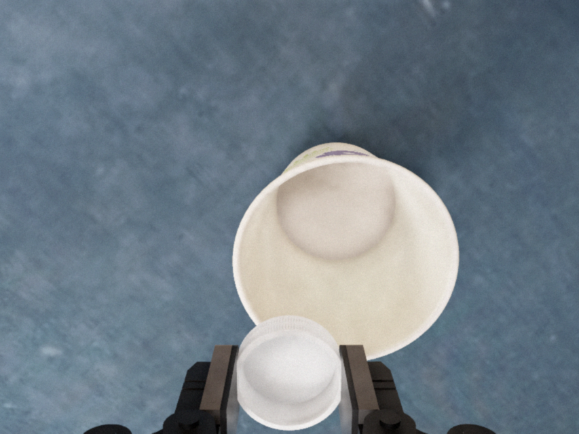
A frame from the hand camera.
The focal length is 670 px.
The white bottle cap at 292,386 appears at a camera distance of 20.7 cm.
Between the spot at pixel 307,334 and the paper cup at 350,267, the lens is nearest to the spot at pixel 307,334.
In the comparison between the spot at pixel 74,87 and the spot at pixel 271,304, the closer to the camera is the spot at pixel 271,304.
The scene depth at the spot at pixel 443,429 is 33.5 cm.
Seen from the camera, the spot at pixel 501,332 lies at a depth of 31.9 cm.
